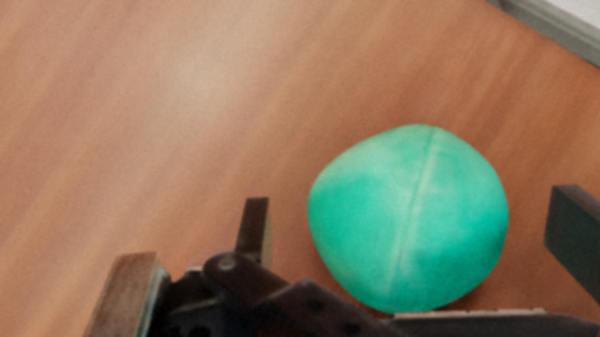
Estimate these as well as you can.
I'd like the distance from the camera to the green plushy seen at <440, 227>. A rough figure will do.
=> 14 centimeters
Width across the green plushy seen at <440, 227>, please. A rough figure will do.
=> 6 centimeters
